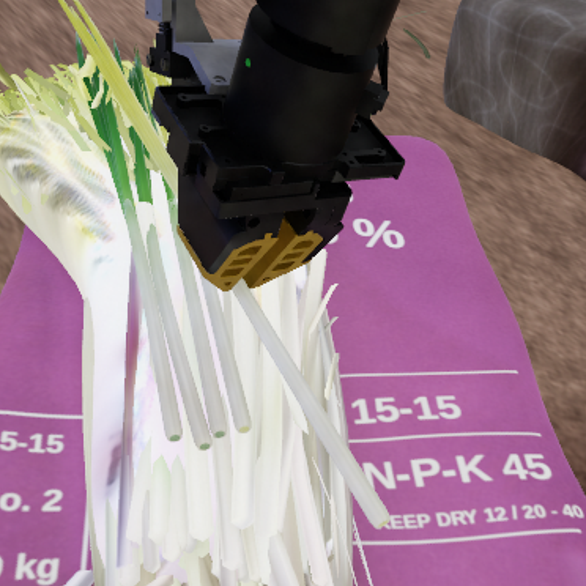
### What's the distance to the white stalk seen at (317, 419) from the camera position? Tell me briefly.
40.0 cm, roughly.

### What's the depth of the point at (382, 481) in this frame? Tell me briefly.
That's 51.2 cm.

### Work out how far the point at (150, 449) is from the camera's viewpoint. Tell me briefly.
The depth is 45.4 cm.

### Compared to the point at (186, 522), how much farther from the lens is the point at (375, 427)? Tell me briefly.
Roughly 11.3 cm farther from the camera.

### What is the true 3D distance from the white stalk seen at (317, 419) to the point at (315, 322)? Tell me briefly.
roughly 13.0 cm

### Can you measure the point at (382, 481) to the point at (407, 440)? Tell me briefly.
3.5 cm

